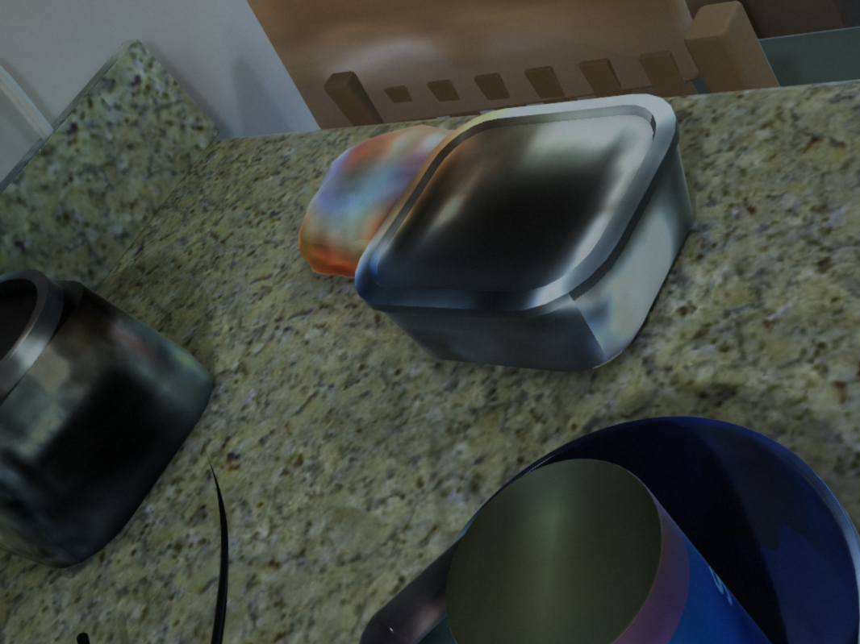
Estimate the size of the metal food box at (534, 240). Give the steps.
True span ≈ 17.8 cm
Endpoints: (359, 260), (691, 223)
Apparent span = sqrt((691 - 359)^2 + (260 - 223)^2) = 334 px
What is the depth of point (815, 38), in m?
1.26
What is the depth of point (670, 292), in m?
0.56
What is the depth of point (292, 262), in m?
0.77
